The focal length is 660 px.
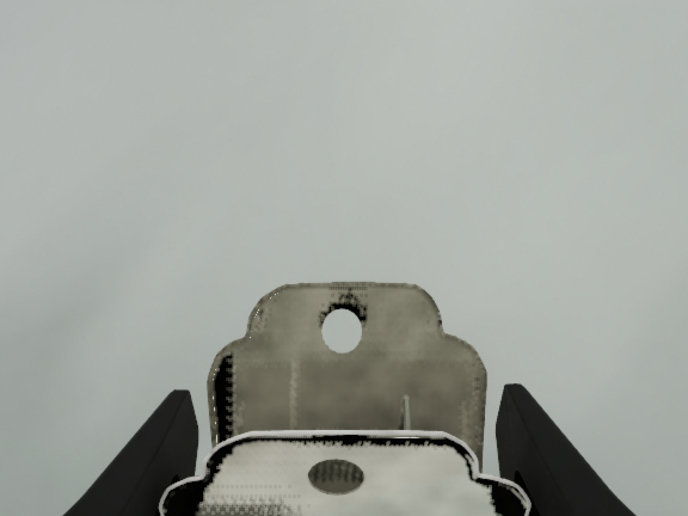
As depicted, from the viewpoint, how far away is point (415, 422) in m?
0.137

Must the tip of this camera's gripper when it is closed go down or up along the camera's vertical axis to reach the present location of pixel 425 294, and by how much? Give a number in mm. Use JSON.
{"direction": "up", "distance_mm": 21}

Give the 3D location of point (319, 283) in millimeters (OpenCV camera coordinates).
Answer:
(-5, 5, 131)

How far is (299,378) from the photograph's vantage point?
136 millimetres

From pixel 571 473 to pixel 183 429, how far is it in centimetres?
6.6

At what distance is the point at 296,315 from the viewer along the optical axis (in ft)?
0.437

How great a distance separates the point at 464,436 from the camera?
137mm

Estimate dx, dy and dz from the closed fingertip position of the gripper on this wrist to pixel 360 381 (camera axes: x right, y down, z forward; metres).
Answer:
(0.003, -0.003, 0.010)

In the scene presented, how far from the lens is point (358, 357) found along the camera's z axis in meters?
0.135

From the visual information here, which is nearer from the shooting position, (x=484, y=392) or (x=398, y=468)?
(x=398, y=468)

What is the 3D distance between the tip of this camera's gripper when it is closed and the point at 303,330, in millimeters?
18

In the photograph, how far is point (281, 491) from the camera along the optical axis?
9.8 cm

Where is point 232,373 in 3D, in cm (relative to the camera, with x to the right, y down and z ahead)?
(-2.3, 2.4, 13.5)

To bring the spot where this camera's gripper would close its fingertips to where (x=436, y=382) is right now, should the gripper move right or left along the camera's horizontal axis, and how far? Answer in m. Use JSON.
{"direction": "right", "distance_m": 0.019}

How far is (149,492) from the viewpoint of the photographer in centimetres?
10.1

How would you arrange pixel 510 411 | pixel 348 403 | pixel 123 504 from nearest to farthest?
pixel 123 504 → pixel 510 411 → pixel 348 403

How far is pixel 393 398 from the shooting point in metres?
0.136

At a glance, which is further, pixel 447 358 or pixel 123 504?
pixel 447 358

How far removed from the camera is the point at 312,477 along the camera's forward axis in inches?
5.51

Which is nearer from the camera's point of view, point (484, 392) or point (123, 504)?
point (123, 504)

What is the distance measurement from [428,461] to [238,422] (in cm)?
5.7

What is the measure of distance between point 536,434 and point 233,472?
0.047 m

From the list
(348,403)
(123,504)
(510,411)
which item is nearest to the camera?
(123,504)

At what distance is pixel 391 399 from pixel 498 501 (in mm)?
40

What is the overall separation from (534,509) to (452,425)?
2.8 centimetres

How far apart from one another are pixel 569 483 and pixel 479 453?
47 millimetres

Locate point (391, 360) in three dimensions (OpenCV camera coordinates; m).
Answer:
(0.010, 0.021, 0.135)
